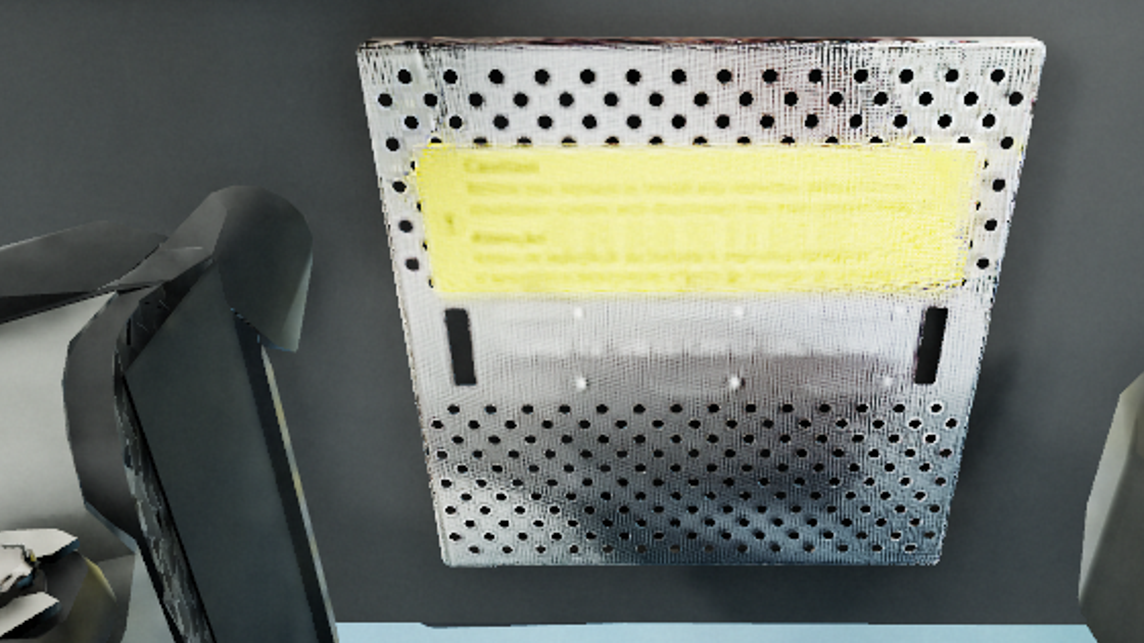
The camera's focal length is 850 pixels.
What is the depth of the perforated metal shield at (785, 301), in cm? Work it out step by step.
Actual span ≈ 7.8 cm
Edge pixels: (398, 301), (994, 301)
Apparent span = 994 - 398 = 596 px
Distance = focal length * actual span / apparent span = 850 * 7.8 / 596 = 11.1 cm
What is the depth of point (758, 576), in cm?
13.9
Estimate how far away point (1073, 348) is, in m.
0.12
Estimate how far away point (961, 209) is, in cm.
10.4
